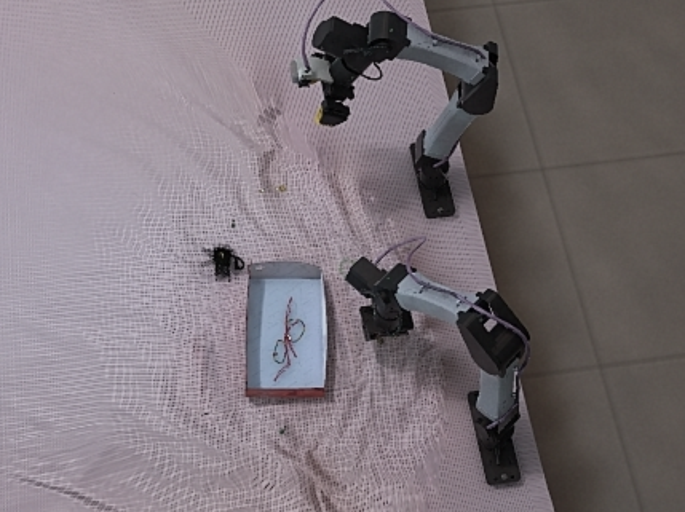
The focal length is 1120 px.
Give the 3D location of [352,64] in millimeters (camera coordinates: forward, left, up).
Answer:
(2178, -19, 373)

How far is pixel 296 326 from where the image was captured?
2.41 m

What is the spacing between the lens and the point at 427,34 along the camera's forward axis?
2127mm

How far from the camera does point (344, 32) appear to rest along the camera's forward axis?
2.12m

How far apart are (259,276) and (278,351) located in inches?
7.06

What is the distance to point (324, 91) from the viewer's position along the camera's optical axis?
2.22m

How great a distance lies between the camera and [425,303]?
2061 mm

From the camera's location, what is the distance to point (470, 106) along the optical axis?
7.376ft

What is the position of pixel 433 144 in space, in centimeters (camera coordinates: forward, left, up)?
(241.4, -19.5, 24.0)

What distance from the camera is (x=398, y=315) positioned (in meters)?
2.21

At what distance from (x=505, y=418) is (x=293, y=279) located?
56.8 cm

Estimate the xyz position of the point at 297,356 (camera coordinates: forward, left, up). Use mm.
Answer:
(2377, 95, -214)

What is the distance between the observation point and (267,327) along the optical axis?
240.4cm

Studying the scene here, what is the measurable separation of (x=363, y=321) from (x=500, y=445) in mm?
372

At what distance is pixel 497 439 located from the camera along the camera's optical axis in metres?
2.24

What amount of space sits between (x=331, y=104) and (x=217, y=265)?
0.46 metres

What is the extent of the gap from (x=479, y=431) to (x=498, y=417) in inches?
3.00

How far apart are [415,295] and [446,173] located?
53.3 cm
